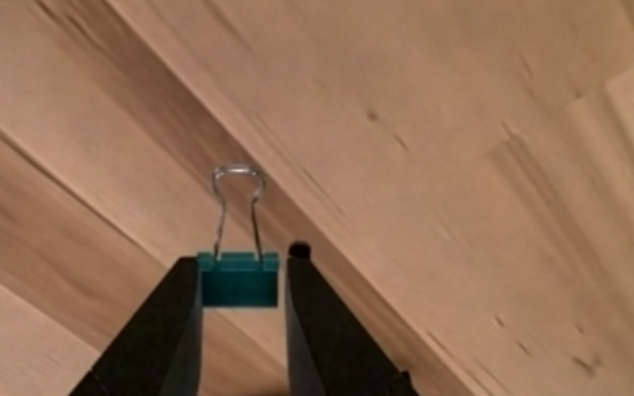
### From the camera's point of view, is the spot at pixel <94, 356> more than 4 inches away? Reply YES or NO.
YES

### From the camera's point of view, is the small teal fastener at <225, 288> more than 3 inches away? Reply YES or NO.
YES

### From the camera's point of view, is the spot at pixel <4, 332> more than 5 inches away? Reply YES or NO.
YES

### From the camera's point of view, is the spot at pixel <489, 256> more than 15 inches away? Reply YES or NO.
NO

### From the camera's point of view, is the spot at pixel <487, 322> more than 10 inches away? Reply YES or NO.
NO

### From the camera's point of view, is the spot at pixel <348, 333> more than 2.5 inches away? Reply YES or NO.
YES

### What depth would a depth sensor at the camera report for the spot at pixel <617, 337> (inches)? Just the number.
8.1

